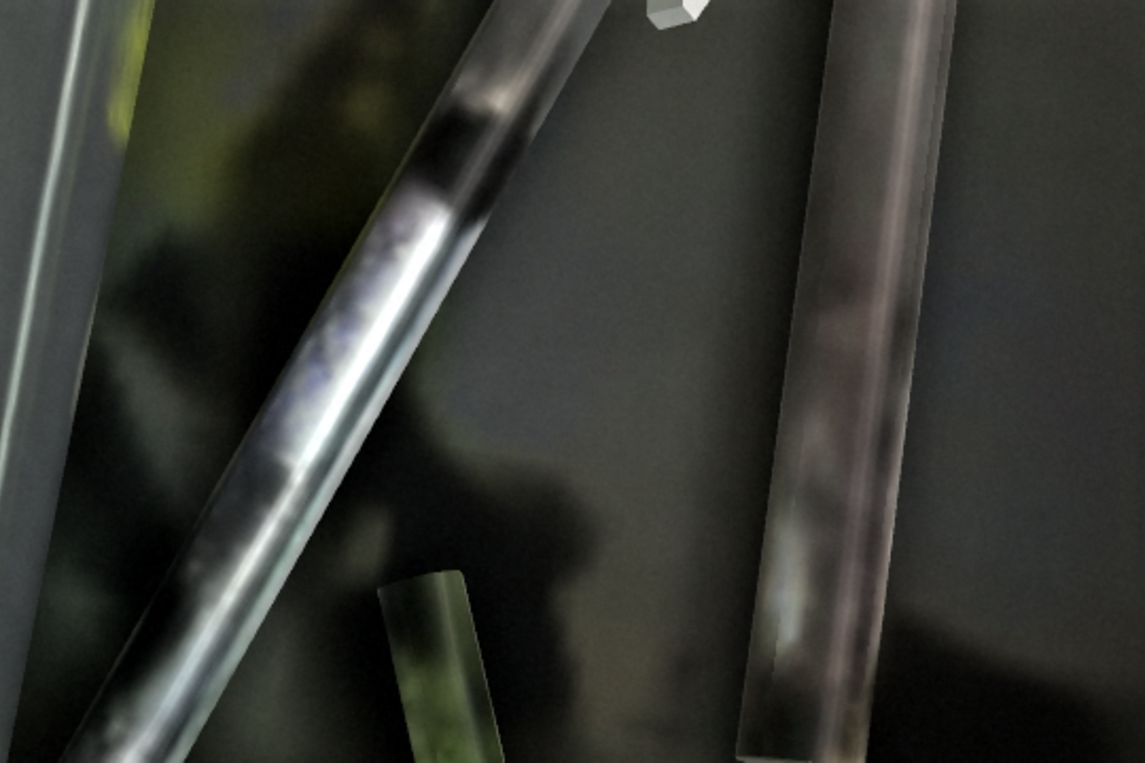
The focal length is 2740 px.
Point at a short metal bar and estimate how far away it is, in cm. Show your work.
Position in the image: (870, 193)
Endpoints: (784, 373), (909, 388)
Apparent size = √((909 − 784)² + (388 − 373)²) = 126 px
Physical size ≈ 1.4 cm
Depth = focal length × physical size / apparent size = 2740 × 1.4 / 126 = 30.4 cm
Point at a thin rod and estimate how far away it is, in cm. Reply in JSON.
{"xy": [454, 706], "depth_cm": 29.5}
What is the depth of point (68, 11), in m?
0.265
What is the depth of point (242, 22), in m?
0.321
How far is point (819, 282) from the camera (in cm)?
30.4
